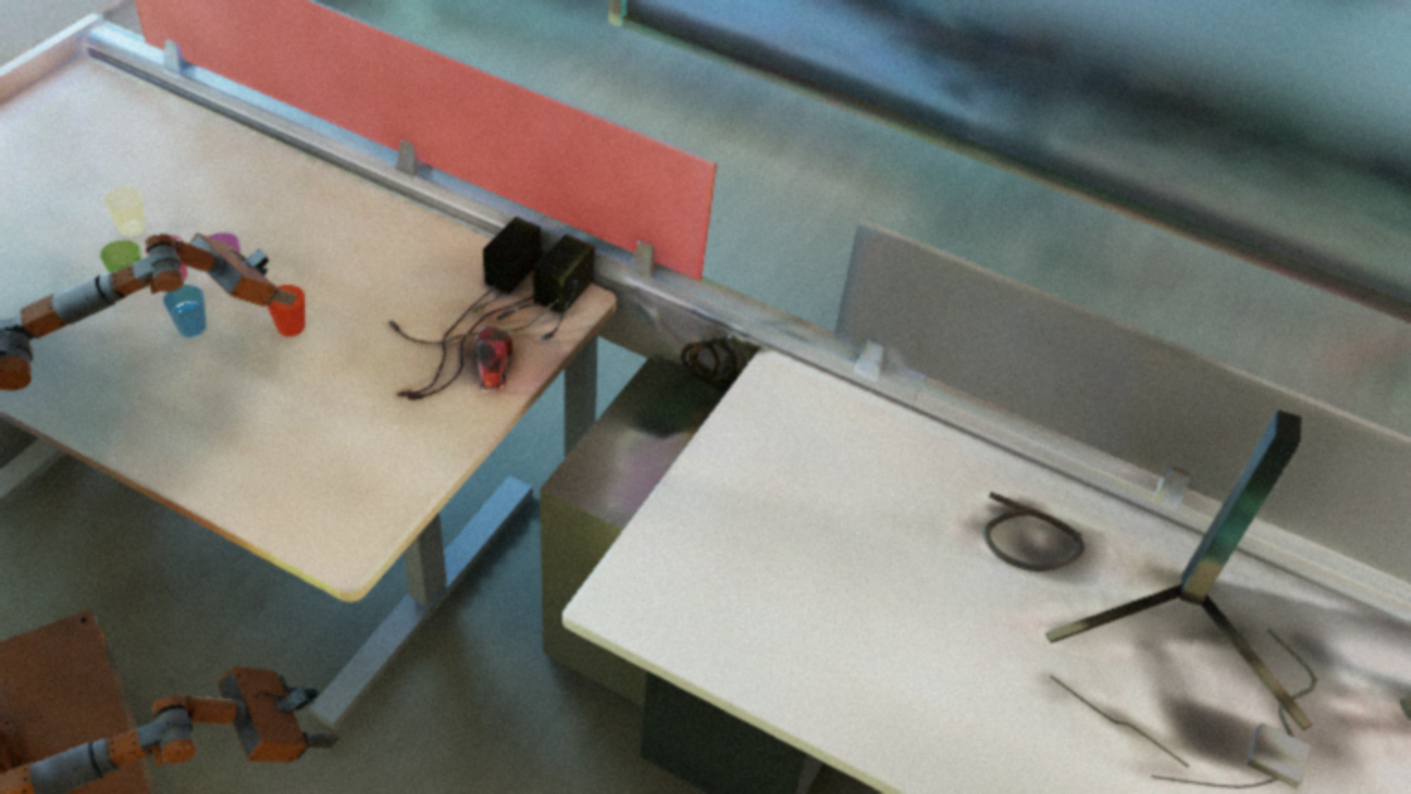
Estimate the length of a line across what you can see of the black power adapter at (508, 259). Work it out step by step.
Actual span ≈ 16.3 cm
Edges: (485, 283), (539, 228)
Span in pixels = √((539 - 485)² + (283 - 228)²) = 77 px
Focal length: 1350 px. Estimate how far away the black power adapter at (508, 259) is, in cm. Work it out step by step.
Depth = focal length · actual span / span in pixels = 1350 · 16.3 / 77 = 285.8 cm
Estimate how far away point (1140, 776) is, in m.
2.178
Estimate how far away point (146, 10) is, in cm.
312.2
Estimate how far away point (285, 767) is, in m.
2.875
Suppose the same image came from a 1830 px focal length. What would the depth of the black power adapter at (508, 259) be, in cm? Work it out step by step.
Depth = focal length · actual span / span in pixels = 1830 · 16.3 / 77 = 387.4 cm
